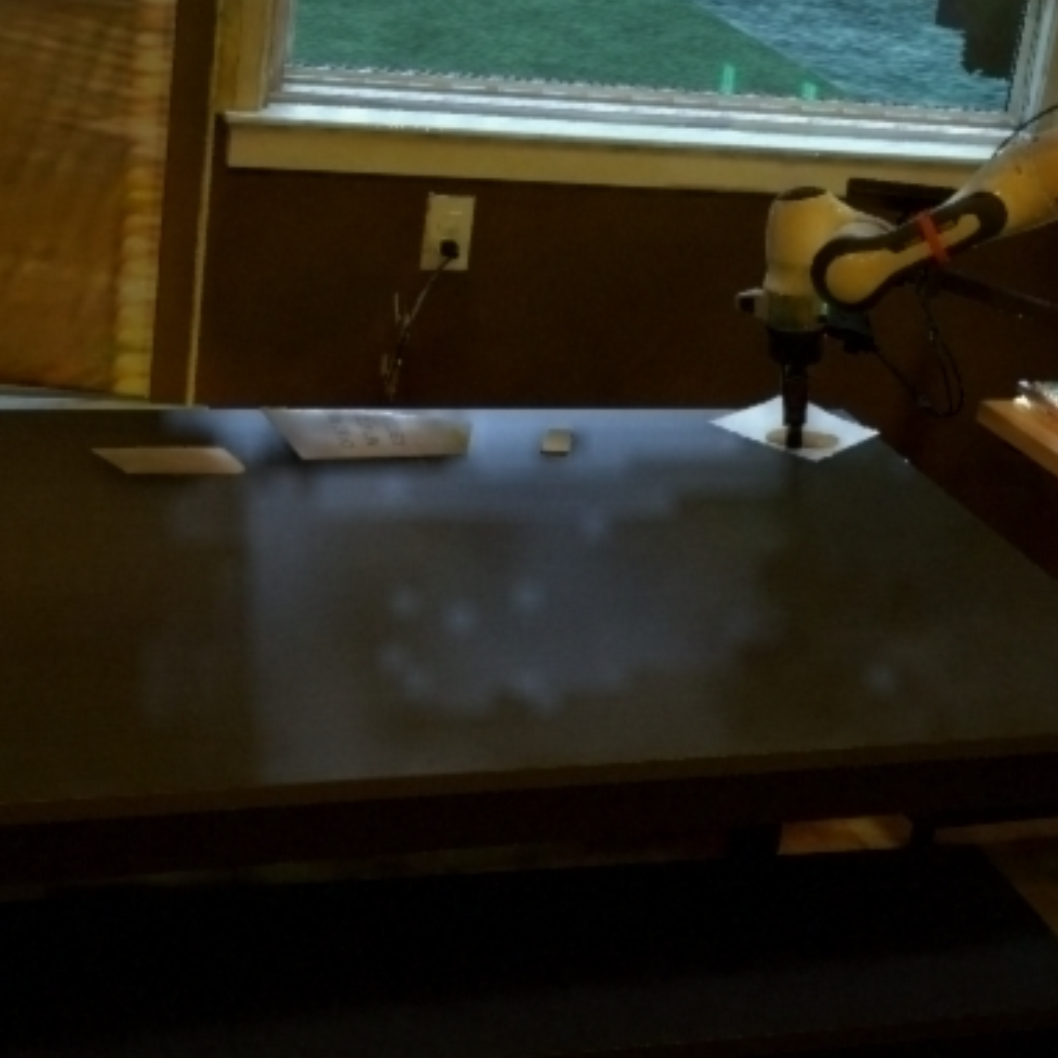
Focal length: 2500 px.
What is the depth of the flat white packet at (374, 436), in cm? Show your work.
Actual size ≈ 24.4 cm
Opposite edges: (281, 432), (469, 441)
Apparent size = √((469 − 281)² + (441 − 432)²) = 188 px
Distance from the camera = focal length × actual size ÷ apparent size = 2500 × 24.4 ÷ 188 = 324.5 cm
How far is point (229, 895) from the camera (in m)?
2.64
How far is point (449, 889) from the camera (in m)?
2.72
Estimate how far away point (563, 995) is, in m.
2.56
